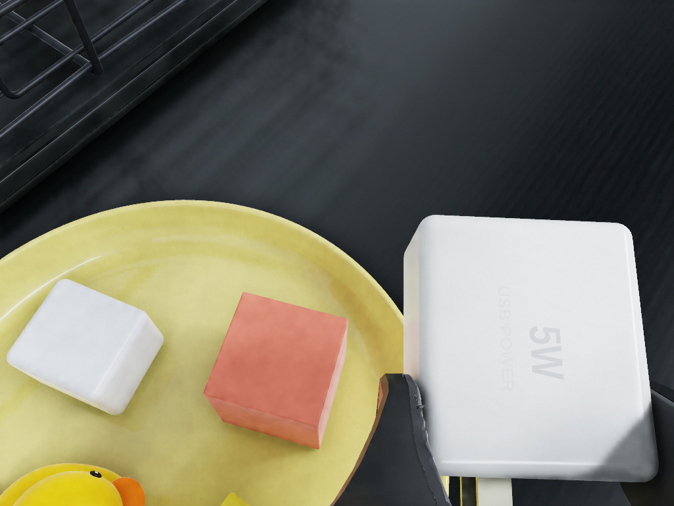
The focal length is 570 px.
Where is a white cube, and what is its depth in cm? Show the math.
Position in the image: (97, 365)
Edge pixels: (34, 313), (143, 376)
Size in the image = √((143 - 34)² + (376 - 313)²) = 126 px
Physical size ≈ 4.1 cm
Distance = focal length · physical size / size in the image = 570 · 4.1 / 126 = 18.5 cm
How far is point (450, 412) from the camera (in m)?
0.10
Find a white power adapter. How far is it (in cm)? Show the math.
Position in the image: (538, 353)
Edge pixels: (507, 218), (538, 478)
Size in the image = √((538 - 507)² + (478 - 218)²) = 262 px
Physical size ≈ 4.9 cm
Distance = focal length · physical size / size in the image = 570 · 4.9 / 262 = 10.7 cm
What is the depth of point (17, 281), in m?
0.21
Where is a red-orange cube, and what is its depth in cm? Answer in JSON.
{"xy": [251, 379], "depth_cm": 17.0}
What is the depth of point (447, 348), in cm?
10.8
